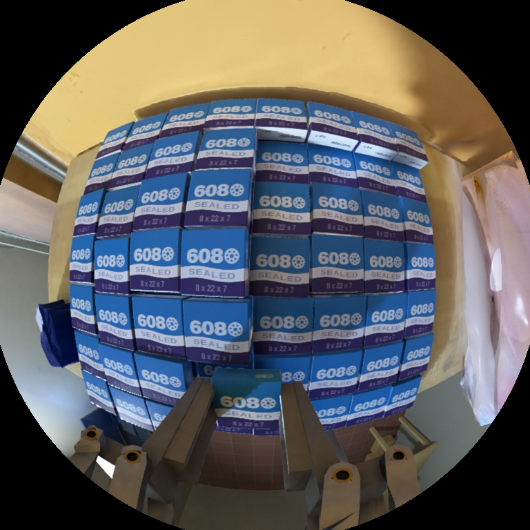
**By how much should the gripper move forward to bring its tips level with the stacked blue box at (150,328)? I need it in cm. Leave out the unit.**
0.5

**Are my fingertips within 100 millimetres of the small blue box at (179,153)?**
No.

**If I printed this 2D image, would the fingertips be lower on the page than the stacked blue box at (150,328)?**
Yes.

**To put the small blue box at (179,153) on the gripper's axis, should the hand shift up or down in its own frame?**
up

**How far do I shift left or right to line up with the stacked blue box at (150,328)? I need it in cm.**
5.7 left

